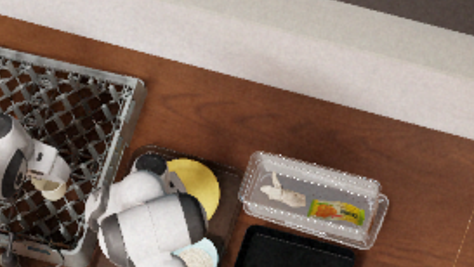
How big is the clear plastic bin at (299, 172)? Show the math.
Actual size ≈ 32.7 cm
Edge pixels: (243, 178), (376, 212)
Size in the image = sqrt((376 - 243)^2 + (212 - 178)^2) = 137 px
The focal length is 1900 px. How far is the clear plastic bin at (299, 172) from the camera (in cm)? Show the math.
Depth = focal length * actual size / size in the image = 1900 * 32.7 / 137 = 453.5 cm
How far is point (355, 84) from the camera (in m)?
4.442
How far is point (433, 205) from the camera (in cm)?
447.2
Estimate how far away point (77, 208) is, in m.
4.537
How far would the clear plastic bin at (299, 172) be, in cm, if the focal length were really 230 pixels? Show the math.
Depth = focal length * actual size / size in the image = 230 * 32.7 / 137 = 54.9 cm
